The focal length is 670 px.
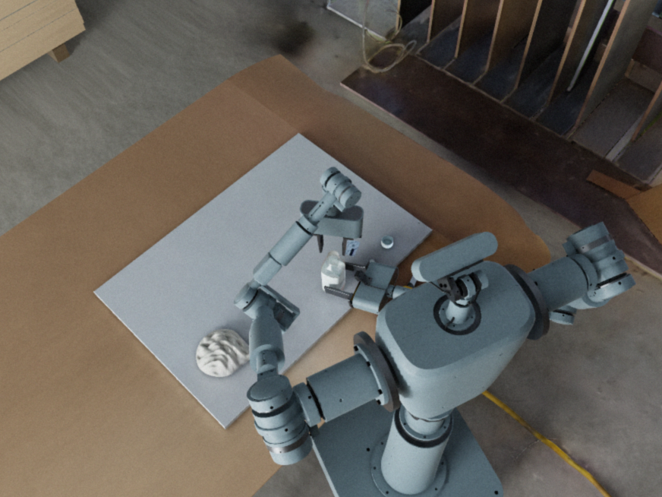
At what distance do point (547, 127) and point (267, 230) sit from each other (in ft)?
6.302

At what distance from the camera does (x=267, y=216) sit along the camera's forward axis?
2215mm

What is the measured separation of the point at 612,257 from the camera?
1.400 m

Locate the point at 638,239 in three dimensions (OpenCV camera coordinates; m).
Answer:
(1.424, -0.044, 3.096)

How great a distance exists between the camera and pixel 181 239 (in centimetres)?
217.0

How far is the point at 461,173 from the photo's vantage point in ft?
7.910

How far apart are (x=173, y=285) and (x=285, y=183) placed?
0.521 meters

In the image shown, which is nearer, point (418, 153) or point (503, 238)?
point (503, 238)

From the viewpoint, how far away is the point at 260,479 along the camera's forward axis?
1774 millimetres

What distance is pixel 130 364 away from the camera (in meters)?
1.958

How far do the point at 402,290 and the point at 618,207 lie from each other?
69.53 inches

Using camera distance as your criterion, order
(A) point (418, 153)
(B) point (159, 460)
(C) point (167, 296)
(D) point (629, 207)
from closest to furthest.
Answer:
(B) point (159, 460) < (C) point (167, 296) < (A) point (418, 153) < (D) point (629, 207)

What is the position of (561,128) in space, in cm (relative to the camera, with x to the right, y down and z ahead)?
(118.7, -61.6, 344.4)

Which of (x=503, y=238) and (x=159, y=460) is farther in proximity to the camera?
(x=503, y=238)

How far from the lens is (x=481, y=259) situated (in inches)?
46.16

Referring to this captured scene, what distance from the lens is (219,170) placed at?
2.346 m

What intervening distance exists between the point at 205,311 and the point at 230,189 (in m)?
0.469
